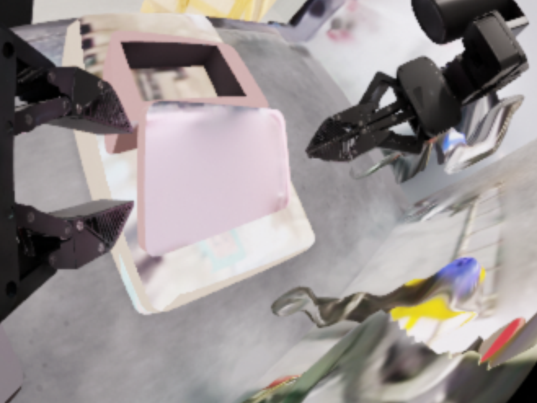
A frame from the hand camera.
Please give the horizontal and the vertical move that line up the jaws with point (100, 167).
A: left 48 millimeters, up 1 millimeter
B: right 48 millimeters, up 1 millimeter
A
Is point (451, 273) positioned less than 160 millimeters from the arm's fingertips?
A: Yes
B: No
B
In the picture from the camera on the wrist, what's the up/down difference between point (133, 69) and the gripper's direction line?
A: up 112 millimeters
B: down 112 millimeters
A
